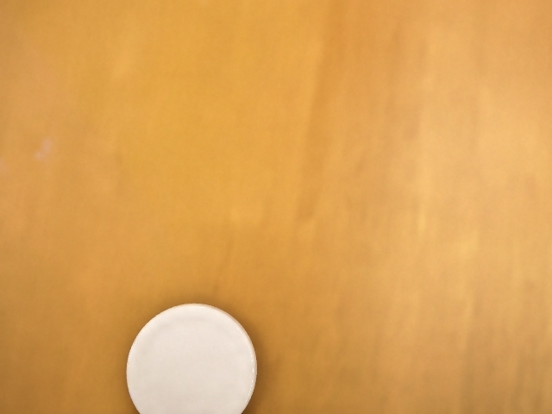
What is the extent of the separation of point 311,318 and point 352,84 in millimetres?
58

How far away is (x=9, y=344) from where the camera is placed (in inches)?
4.30

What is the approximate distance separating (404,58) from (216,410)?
0.095 meters

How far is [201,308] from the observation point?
10.6 centimetres

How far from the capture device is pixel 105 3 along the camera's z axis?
118 mm

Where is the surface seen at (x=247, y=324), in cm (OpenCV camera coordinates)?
(-0.7, 2.8, 11.0)

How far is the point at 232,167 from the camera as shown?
11.4cm

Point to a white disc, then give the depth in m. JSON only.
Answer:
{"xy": [206, 372], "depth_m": 0.105}

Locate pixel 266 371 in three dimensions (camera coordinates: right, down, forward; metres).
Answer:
(-0.002, 0.038, 0.109)

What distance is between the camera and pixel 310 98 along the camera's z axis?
0.379 ft

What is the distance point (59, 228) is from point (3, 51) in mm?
47

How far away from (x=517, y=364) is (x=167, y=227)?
8.8 cm

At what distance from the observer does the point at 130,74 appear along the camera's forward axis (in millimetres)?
116

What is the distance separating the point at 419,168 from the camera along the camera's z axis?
0.114 m

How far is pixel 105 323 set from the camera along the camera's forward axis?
0.360ft
